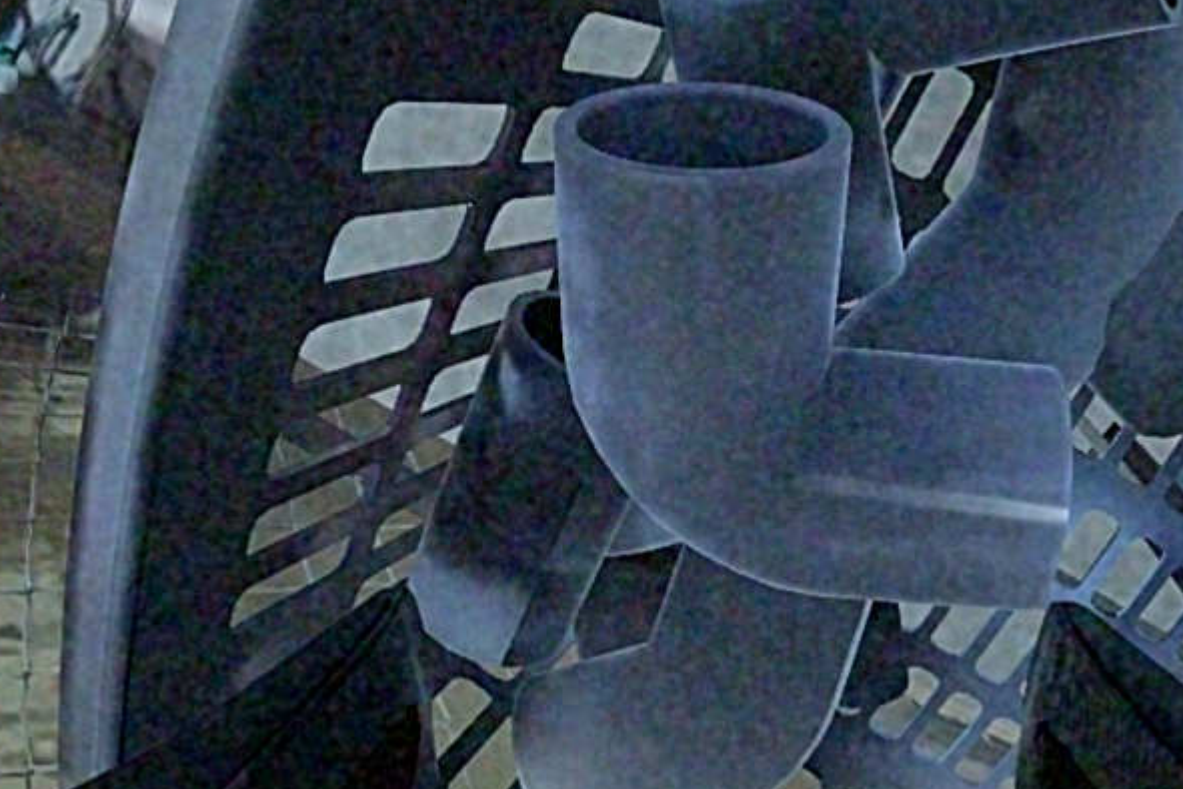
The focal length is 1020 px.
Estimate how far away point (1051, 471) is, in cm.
16.5
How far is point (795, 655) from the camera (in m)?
0.21
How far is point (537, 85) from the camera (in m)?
0.17
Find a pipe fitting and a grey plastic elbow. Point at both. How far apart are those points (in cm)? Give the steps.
Pipe fitting: pixel (693, 703), depth ≈ 20.6 cm
Grey plastic elbow: pixel (677, 391), depth ≈ 15.5 cm
Gap across the image ≈ 6.6 cm
Depth gap = 20.6 − 15.5 = 5.1 cm
Total distance = √(gap across the image² + depth gap²) = √(6.6² + 5.1²) = 8.3 cm
